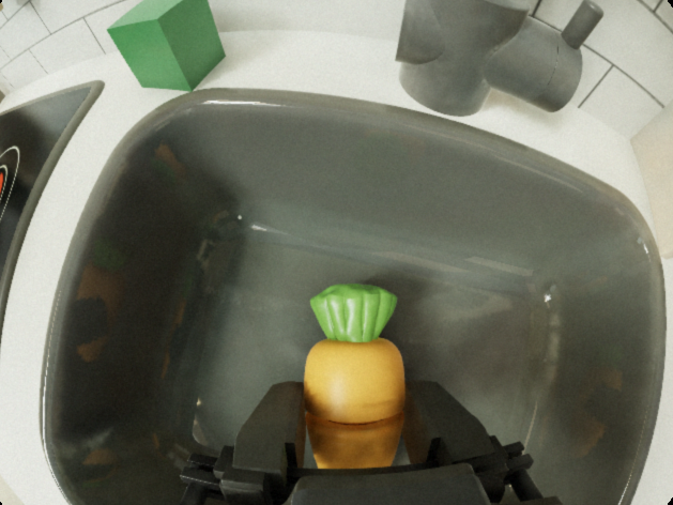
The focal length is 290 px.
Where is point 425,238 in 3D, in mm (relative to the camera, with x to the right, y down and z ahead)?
(41, -7, 129)

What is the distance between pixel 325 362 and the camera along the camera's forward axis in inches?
3.45

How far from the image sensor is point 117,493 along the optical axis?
6.1 centimetres

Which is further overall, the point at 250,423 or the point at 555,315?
the point at 555,315

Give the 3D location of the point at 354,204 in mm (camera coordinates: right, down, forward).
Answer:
(8, -20, 121)

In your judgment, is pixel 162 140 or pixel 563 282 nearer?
pixel 162 140

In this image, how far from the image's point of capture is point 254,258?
0.138 metres

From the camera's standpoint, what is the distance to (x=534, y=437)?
3.99 inches

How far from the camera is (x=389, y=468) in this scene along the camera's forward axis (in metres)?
0.062

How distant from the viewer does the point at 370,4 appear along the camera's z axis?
0.295 feet

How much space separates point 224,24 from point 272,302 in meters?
0.145

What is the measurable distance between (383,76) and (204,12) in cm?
7.8

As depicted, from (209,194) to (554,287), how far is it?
181mm

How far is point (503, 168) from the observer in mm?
85

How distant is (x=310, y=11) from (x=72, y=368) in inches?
6.90

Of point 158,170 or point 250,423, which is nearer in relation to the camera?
point 250,423

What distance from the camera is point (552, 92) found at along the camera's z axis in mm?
65

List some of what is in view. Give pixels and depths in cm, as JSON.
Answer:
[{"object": "tap lever", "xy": [572, 37], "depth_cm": 5.0}, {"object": "green block", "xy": [177, 44], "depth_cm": 7.5}]
